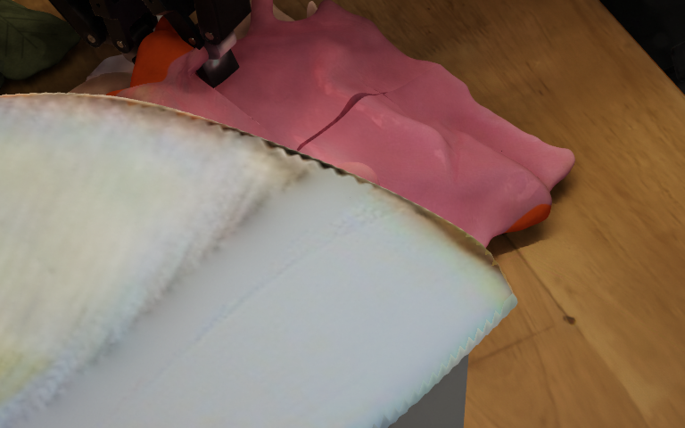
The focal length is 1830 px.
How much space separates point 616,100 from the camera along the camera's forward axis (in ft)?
3.417

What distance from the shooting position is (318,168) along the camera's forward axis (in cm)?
62.9

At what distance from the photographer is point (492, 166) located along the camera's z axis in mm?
954

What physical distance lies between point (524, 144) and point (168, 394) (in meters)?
0.464

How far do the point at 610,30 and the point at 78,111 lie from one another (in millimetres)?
513

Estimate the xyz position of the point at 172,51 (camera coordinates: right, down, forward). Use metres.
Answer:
(-0.085, -0.081, 0.913)

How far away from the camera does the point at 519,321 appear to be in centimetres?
94.1

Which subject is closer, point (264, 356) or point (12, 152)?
point (264, 356)

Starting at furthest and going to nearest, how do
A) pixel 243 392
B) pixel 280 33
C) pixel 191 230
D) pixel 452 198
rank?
pixel 280 33, pixel 452 198, pixel 191 230, pixel 243 392

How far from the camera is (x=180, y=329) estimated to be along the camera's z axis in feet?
1.915

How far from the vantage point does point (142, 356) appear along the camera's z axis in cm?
57.6

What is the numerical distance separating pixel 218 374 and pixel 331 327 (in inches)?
1.60

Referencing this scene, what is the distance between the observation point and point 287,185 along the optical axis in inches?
24.56

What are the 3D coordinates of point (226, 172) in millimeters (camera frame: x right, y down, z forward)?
(-40, -14, 626)

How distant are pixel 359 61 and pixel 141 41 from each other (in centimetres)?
11.6

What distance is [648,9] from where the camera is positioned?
2.367 meters

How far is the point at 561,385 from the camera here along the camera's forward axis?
0.914 meters

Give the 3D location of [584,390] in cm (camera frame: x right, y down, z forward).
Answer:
(12.0, 8.8, 91.2)

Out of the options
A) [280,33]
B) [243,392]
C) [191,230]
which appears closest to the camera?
[243,392]

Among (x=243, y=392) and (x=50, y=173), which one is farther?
(x=50, y=173)

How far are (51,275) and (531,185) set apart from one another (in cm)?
42.0

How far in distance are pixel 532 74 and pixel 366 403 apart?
0.511 metres

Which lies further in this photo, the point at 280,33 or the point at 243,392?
the point at 280,33
